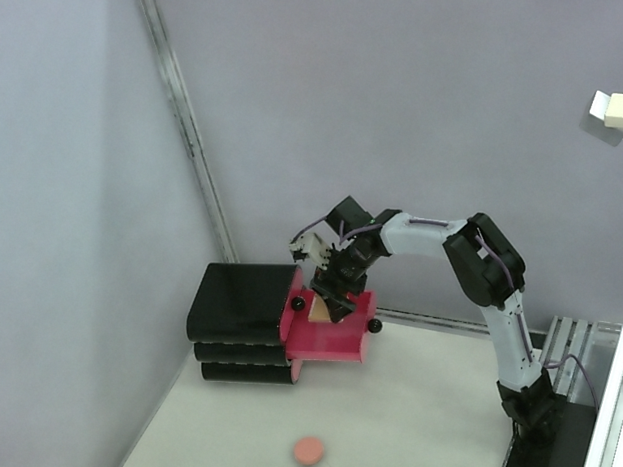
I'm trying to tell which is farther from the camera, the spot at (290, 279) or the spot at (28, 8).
the spot at (290, 279)
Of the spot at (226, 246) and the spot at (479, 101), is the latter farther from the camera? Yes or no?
no
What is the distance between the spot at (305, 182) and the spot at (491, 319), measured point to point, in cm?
around 57 cm
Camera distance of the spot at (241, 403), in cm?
around 214 cm
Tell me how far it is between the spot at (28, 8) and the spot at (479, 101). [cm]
around 78 cm
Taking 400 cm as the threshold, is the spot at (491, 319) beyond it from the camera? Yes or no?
no
